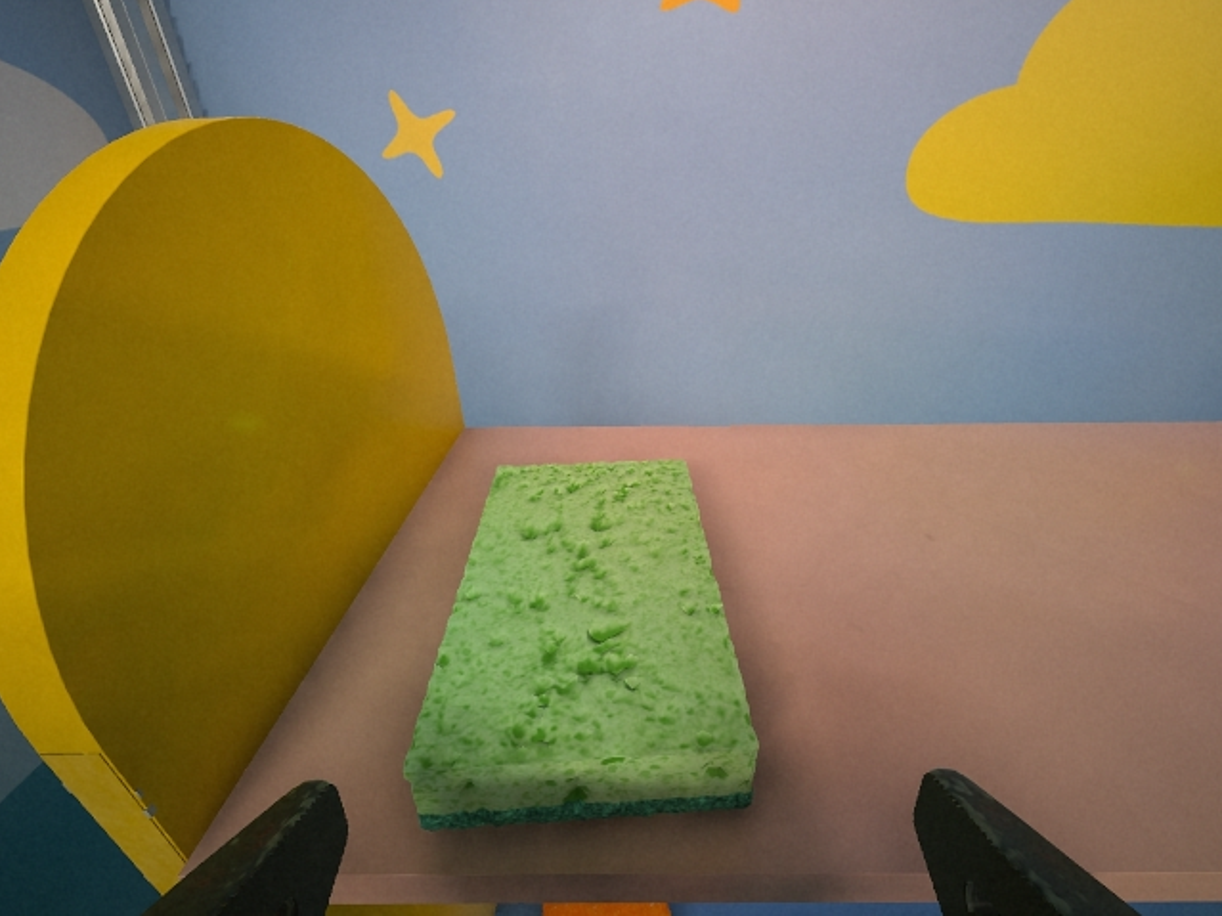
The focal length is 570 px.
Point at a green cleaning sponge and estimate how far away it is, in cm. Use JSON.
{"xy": [643, 666], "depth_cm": 12.9}
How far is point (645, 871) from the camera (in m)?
0.111
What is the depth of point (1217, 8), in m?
0.279
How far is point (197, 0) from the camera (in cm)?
36.1
